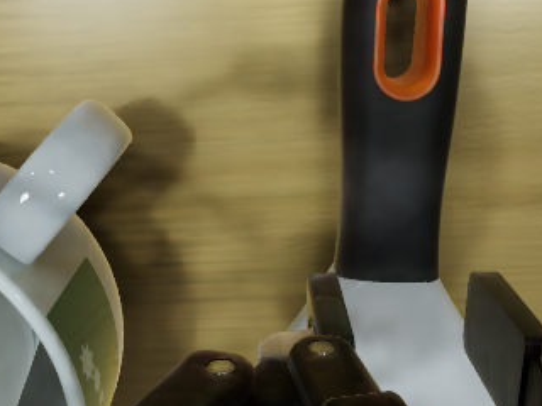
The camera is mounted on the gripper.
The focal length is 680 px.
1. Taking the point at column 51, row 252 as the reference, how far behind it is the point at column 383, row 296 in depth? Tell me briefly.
4.1 centimetres, approximately.
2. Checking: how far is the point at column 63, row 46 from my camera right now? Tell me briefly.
Estimated at 22.6 centimetres.
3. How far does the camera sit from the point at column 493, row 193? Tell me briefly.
Somewhere near 24.2 centimetres.
